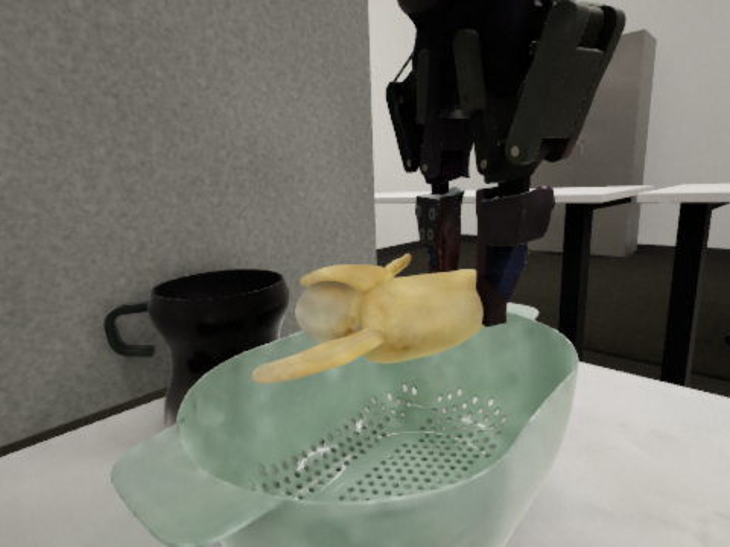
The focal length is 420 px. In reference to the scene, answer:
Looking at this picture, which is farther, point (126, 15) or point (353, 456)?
point (126, 15)

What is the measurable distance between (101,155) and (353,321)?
0.32 metres

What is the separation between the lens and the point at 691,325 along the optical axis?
1.19 meters

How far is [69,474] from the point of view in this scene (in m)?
0.31

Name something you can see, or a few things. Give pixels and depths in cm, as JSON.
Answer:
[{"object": "yellow peeled banana", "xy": [417, 316], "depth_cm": 19.9}]

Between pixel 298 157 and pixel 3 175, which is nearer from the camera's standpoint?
pixel 3 175

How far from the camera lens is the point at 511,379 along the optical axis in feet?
1.11

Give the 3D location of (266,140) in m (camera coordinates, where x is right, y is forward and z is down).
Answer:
(-0.119, 0.503, -0.160)

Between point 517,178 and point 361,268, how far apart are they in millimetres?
85

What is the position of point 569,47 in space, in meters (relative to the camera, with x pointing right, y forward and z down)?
(0.074, 0.157, -0.082)

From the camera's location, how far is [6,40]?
1.047 ft

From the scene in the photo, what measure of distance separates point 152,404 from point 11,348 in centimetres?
13.1

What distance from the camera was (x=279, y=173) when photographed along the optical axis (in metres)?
0.52

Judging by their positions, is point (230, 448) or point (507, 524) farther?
point (230, 448)

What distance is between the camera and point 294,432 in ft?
1.01

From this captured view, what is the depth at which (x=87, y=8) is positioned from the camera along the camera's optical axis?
0.36m

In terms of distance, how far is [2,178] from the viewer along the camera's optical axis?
1.071 ft

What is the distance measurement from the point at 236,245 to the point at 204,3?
0.25 m
